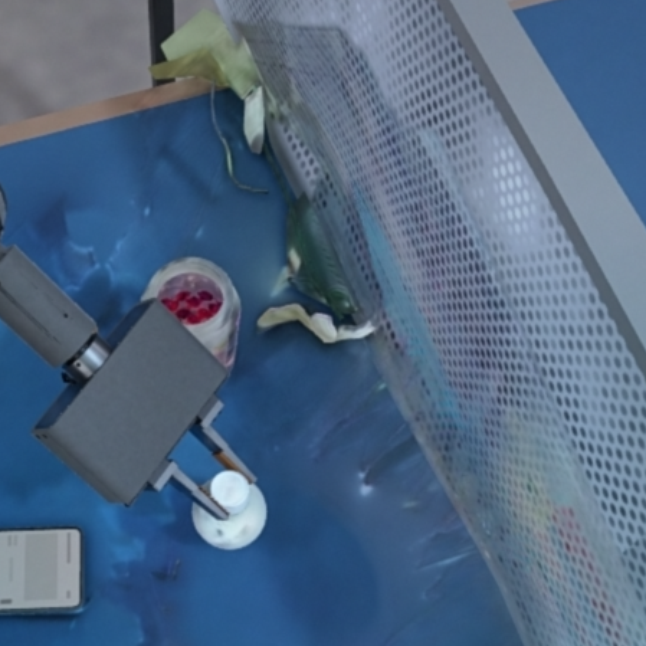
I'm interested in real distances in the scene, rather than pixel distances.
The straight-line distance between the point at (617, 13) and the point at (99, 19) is 1246 mm.
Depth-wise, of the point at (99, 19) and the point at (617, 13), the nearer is the point at (617, 13).
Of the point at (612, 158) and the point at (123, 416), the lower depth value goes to the point at (123, 416).
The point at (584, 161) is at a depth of 695 mm.
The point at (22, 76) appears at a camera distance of 2134 mm.
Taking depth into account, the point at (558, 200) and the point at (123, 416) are 341 mm apart.
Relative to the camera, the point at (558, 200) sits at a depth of 684 mm.
